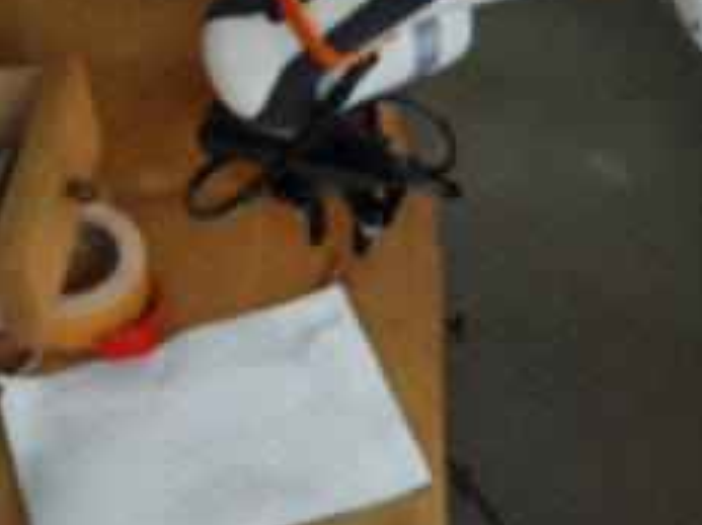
1. How far away does the point at (493, 477) sit from the point where this was shot? Tell me briefly.
Roughly 1.81 meters.
2. So how far away from us is the white paper at (323, 435) in this picture? Tell me briefly.
The camera is 0.97 meters from the white paper at (323, 435).
3. How much more depth does the point at (575, 338) have than the point at (92, 277)? Tell me briefly.
It's 0.90 meters farther away.
4. Which is the more faraway one, the point at (426, 450) or the point at (578, 402)? Tell me briefly.
The farther one is the point at (578, 402).
